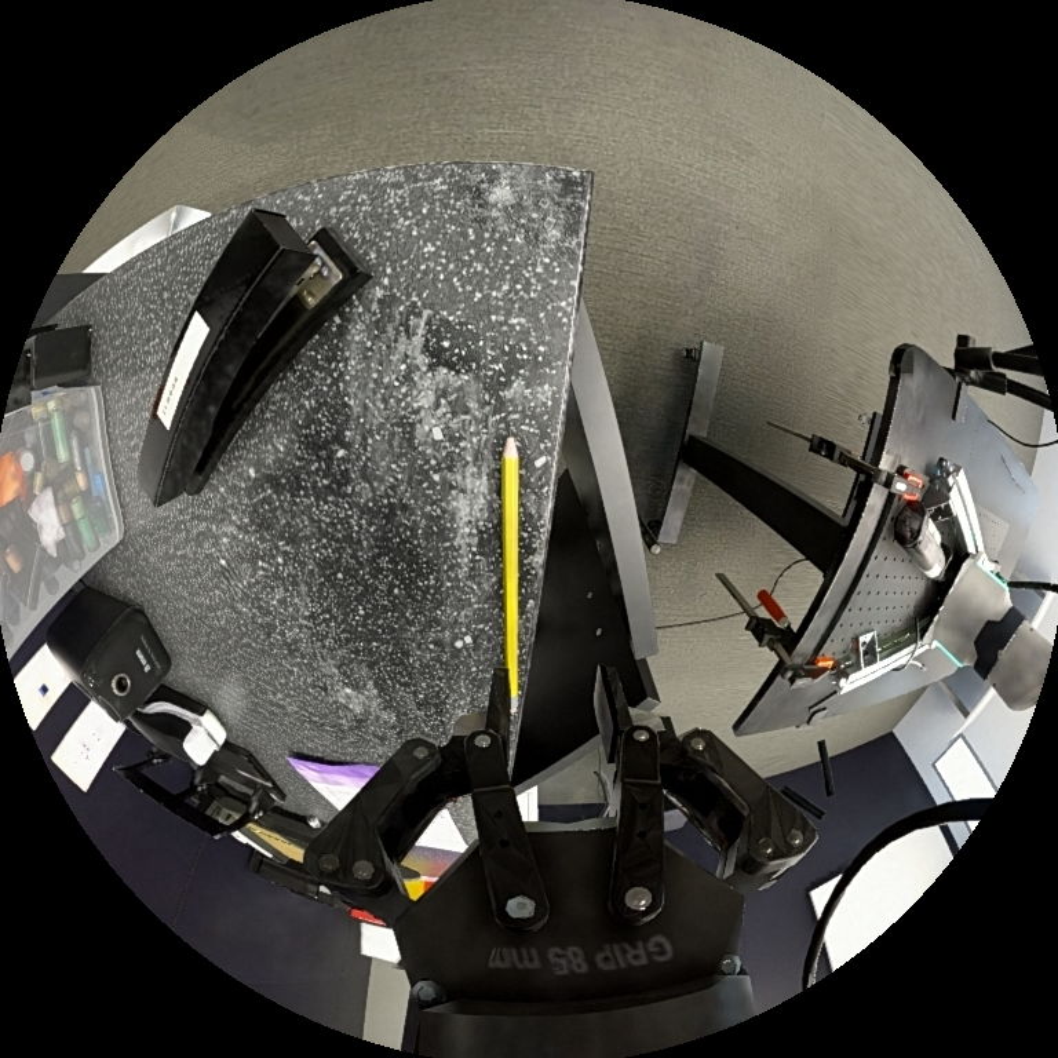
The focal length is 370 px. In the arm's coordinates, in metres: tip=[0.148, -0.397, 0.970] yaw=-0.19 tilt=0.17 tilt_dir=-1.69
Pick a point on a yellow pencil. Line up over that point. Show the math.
Yellow pencil: at (509, 608)
Going straight down, the gripper lands at: (528, 406)
Error right in the picture ≈ -0.020 m
Error up in the picture ≈ 0.003 m
Picture right, in the arm's axes = (cos(yaw), sin(yaw)) = (cos(-0.19), sin(-0.19)) = (0.982, -0.189)
Picture up, in the arm's axes = (-sin(yaw), cos(yaw)) = (0.189, 0.982)
Move = error right × picture right + error up × picture up = -0.020 × (0.982, -0.189) + 0.003 × (0.189, 0.982) = (-0.019, 0.007) m
Target = tip + move = (0.148, -0.397) + (-0.019, 0.007) = (0.129, -0.390) m
Distance to move = √((-0.019)² + 0.007²) = 0.02025 m
Lined up already (within 0.02 m)? 0.02025 ≥ 0.02, so no
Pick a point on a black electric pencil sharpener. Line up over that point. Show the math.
Black electric pencil sharpener: at (139, 650)
Going straight down, the gripper lands at: (528, 406)
Error right in the picture ≈ -0.376 m
Error up in the picture ≈ -0.065 m
Picture right, in the arm's axes = (cos(yaw), sin(yaw)) = (cos(-0.19), sin(-0.19)) = (0.982, -0.189)
Picture up, in the arm's axes = (-sin(yaw), cos(yaw)) = (0.189, 0.982)
Move = error right × picture right + error up × picture up = -0.376 × (0.982, -0.189) + (-0.065) × (0.189, 0.982) = (-0.382, 0.007) m
Target = tip + move = (0.148, -0.397) + (-0.382, 0.007) = (-0.234, -0.390) m
Distance to move = √((-0.382)² + 0.007²) = 0.382 m
Lined up already (within 0.02 m)? 0.382 ≥ 0.02, so no
